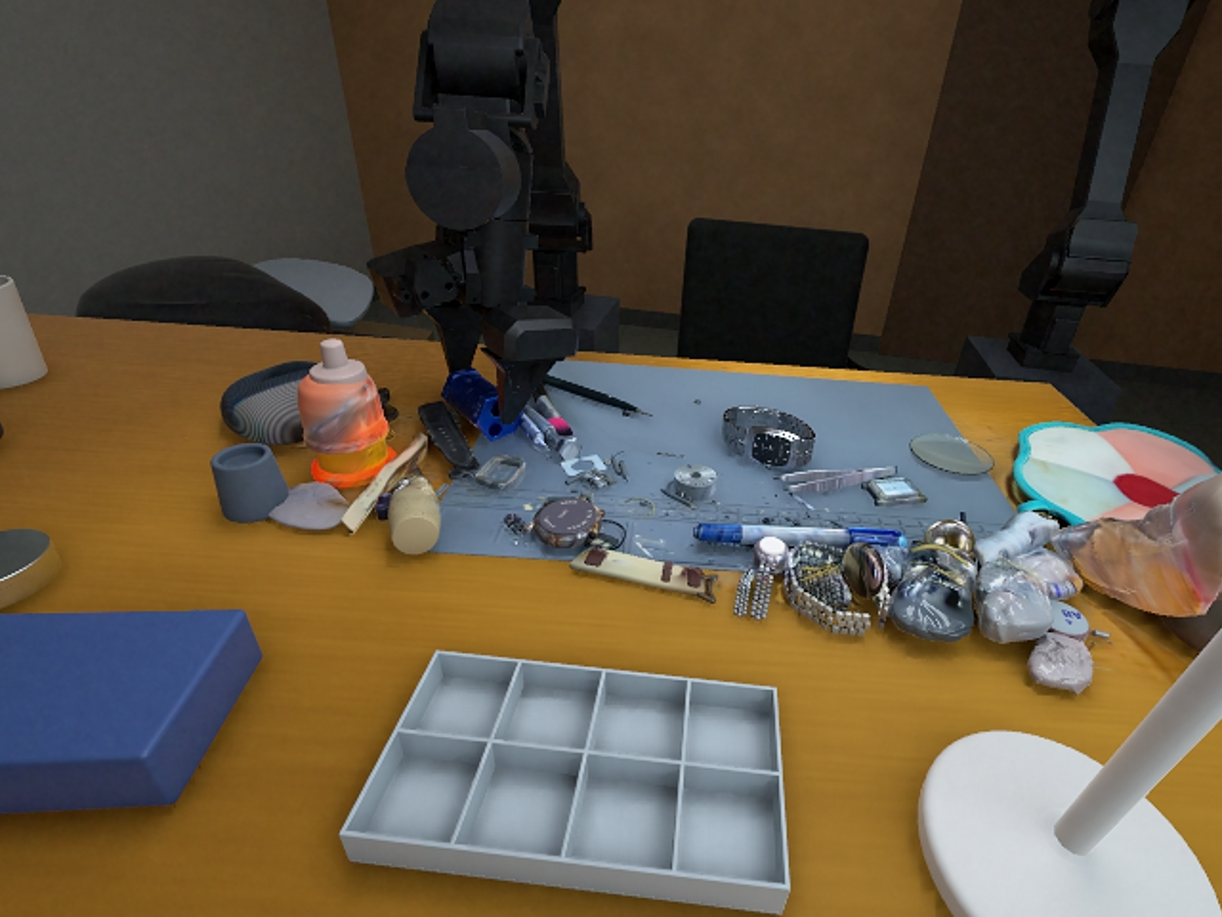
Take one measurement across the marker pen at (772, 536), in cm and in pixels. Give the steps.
True size ~ 14.4 cm
Opposite edges: (693, 534), (906, 540)
Size in the image = sqrt((906 - 693)**2 + (540 - 534)**2) = 213 px
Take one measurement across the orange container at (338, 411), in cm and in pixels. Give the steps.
True size ~ 10.4 cm
Opposite edges: (320, 344), (360, 486)
Size in the image = sqrt((360 - 320)**2 + (486 - 344)**2) = 148 px
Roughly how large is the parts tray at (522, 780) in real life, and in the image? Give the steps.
True size ~ 17.7 cm
Opposite edges: (382, 752), (784, 801)
Size in the image = sqrt((784 - 382)**2 + (801 - 752)**2) = 405 px
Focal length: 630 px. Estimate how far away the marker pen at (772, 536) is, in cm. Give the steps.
Depth = focal length * true size / size in the image = 630 * 14.4 / 213 = 42.6 cm
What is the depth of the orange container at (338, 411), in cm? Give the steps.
Depth = focal length * true size / size in the image = 630 * 10.4 / 148 = 44.3 cm
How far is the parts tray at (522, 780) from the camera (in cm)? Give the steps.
Depth = focal length * true size / size in the image = 630 * 17.7 / 405 = 27.5 cm
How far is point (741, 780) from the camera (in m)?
0.271
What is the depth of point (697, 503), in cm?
46.8
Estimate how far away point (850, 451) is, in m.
0.550
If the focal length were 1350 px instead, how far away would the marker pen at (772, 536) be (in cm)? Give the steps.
Depth = focal length * true size / size in the image = 1350 * 14.4 / 213 = 91.3 cm
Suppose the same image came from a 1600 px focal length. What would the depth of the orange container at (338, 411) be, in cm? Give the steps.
Depth = focal length * true size / size in the image = 1600 * 10.4 / 148 = 112.4 cm
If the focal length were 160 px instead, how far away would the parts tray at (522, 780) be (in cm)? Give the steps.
Depth = focal length * true size / size in the image = 160 * 17.7 / 405 = 7.0 cm
